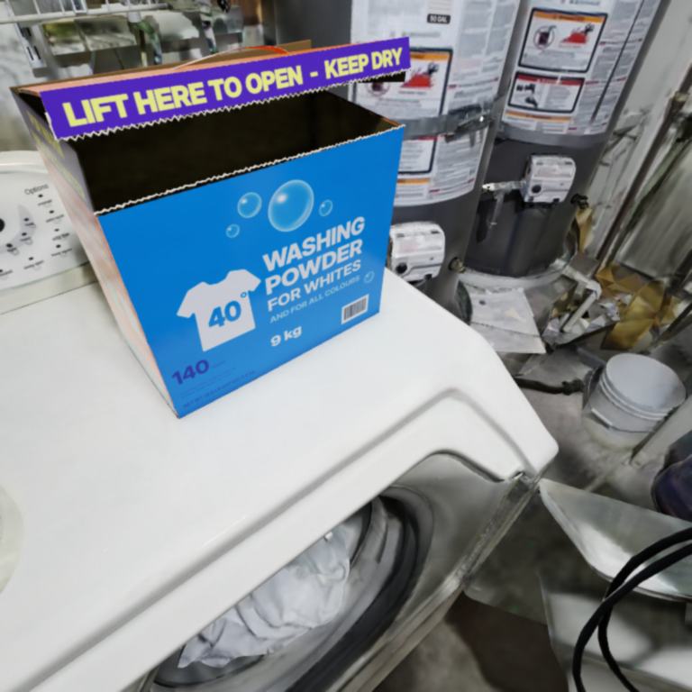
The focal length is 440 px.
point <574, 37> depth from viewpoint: 101.2 centimeters
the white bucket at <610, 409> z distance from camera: 144.2 centimeters
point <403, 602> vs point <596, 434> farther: Point <596, 434>
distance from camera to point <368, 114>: 44.1 centimeters
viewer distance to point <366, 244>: 48.6 centimeters
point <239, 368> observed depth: 47.0 centimeters
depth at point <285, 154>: 52.0 centimeters
